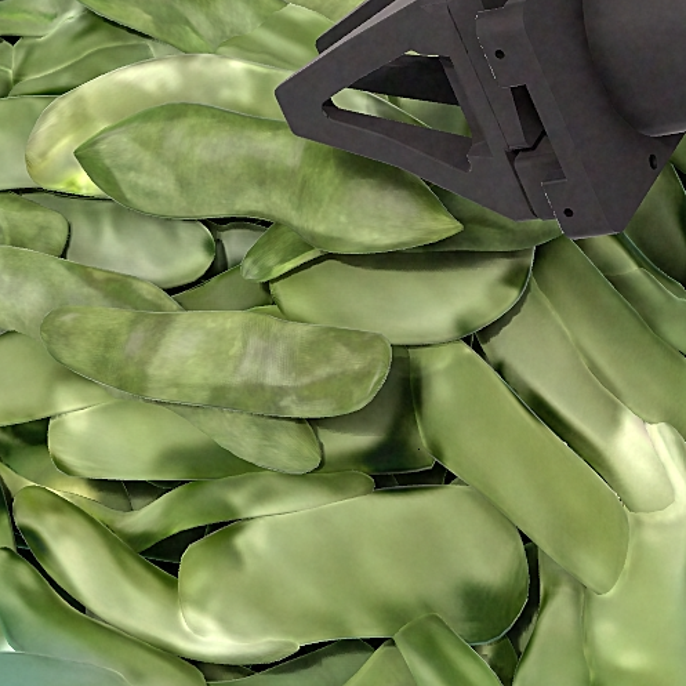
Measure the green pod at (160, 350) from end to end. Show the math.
Real size ≈ 9.8 cm
Opposite edges: (40, 334), (384, 380)
Size in the image = √((384 − 40)² + (380 − 334)²) = 347 px
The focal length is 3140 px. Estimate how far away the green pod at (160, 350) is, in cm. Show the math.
Depth = focal length × real size ÷ size in the image = 3140 × 9.8 ÷ 347 = 88.7 cm
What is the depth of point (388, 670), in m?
0.905
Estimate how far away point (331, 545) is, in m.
0.886
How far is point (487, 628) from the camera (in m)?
0.910
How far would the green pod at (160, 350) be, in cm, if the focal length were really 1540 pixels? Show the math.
Depth = focal length × real size ÷ size in the image = 1540 × 9.8 ÷ 347 = 43.5 cm
